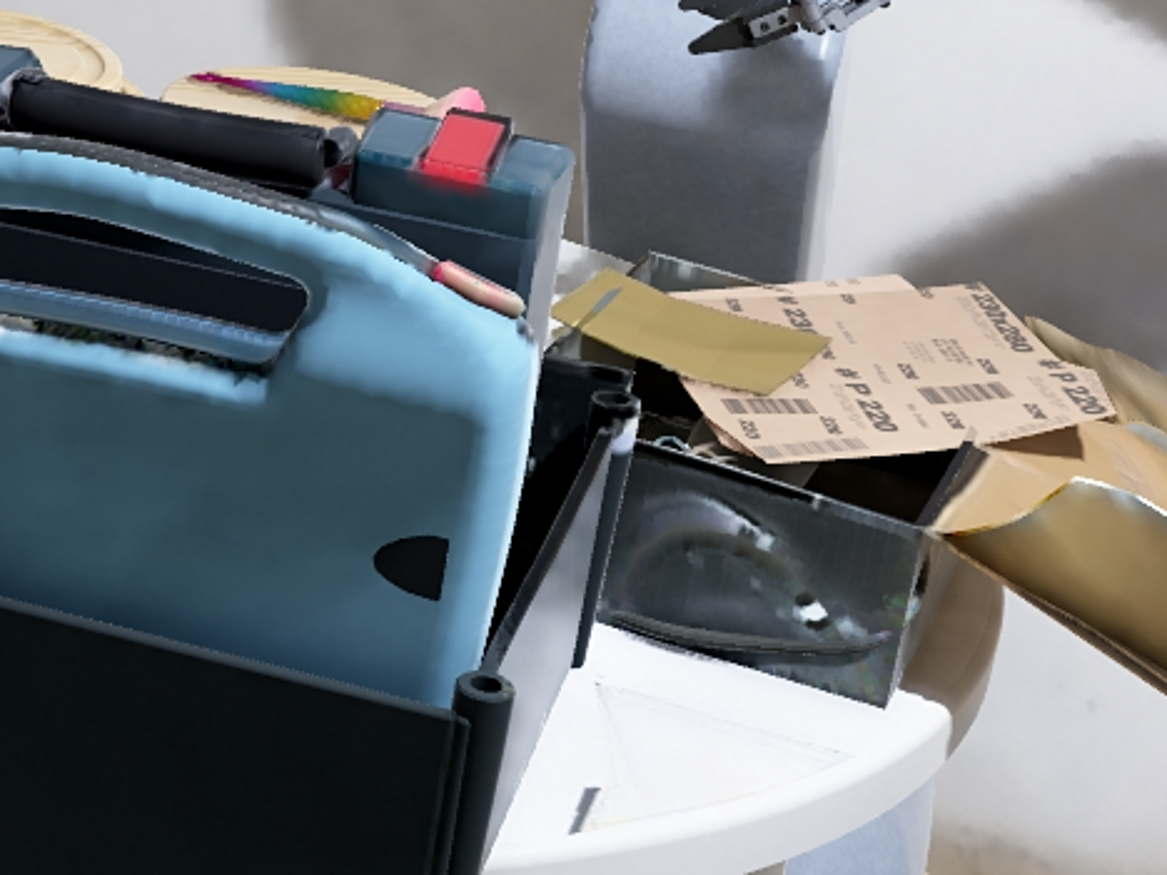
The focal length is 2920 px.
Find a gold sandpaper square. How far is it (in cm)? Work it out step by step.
Position in the image: (644, 307)
Endpoints: (566, 296), (799, 370)
Apparent size = √((799 - 566)² + (370 - 296)²) = 244 px
Actual size ≈ 13.0 cm
Depth = focal length × actual size / apparent size = 2920 × 13.0 / 244 = 155.6 cm
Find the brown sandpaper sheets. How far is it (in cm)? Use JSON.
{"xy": [854, 390], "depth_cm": 150.8}
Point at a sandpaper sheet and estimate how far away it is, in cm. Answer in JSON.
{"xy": [804, 287], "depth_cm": 162.8}
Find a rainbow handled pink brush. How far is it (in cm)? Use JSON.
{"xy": [360, 105], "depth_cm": 182.5}
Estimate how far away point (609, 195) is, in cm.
208.6
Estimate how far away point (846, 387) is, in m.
1.510
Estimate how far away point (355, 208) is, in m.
1.190
